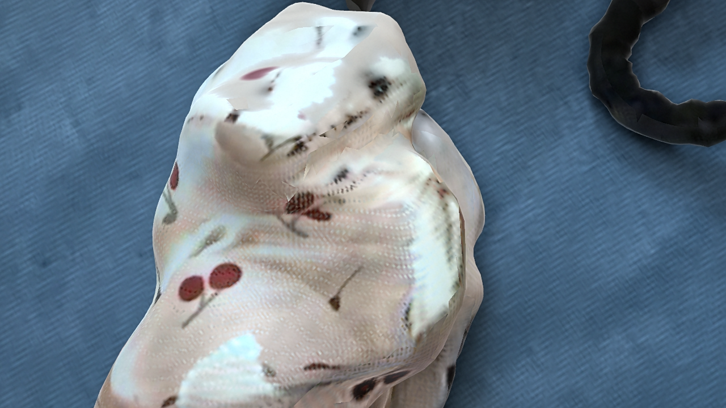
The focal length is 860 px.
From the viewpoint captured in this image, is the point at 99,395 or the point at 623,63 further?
the point at 623,63

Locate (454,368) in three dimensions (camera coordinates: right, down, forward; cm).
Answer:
(1.6, 2.9, 15.4)

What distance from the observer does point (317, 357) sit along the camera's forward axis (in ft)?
0.370

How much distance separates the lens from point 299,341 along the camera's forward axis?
11.4 centimetres

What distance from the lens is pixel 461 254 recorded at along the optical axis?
0.401ft

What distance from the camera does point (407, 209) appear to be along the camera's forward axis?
119 millimetres

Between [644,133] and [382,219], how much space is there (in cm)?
8.2

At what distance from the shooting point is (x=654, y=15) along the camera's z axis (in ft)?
0.595

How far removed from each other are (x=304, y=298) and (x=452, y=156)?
0.054m

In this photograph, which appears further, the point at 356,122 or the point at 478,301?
the point at 478,301

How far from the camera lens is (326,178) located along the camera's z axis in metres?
0.119

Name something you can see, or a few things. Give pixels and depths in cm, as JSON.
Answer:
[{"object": "black hair tie", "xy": [614, 42], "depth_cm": 17.8}, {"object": "cream spotted scrunchie", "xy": [342, 232], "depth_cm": 11.8}]

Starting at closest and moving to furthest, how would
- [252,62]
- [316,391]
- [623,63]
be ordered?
[316,391] → [252,62] → [623,63]

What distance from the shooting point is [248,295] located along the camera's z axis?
118 mm

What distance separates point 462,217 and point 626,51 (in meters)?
0.075

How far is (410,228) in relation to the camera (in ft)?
0.386

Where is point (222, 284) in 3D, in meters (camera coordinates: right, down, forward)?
(-0.019, 0.011, 0.118)
